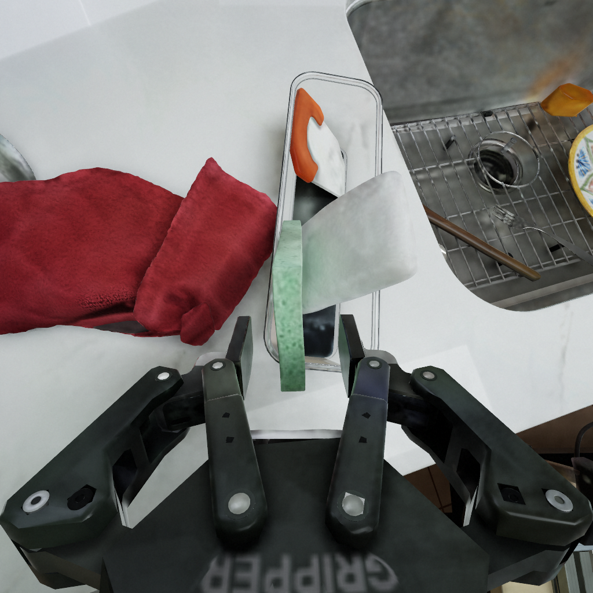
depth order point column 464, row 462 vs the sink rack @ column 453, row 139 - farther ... The sink rack @ column 453, row 139
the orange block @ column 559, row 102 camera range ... 25 in
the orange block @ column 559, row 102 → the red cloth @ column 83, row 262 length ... 32 in
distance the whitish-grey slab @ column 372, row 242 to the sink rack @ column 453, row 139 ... 22 in
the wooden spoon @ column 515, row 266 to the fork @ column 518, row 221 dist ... 4 in
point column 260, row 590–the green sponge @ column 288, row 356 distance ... 4 in
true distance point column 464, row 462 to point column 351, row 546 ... 2 in
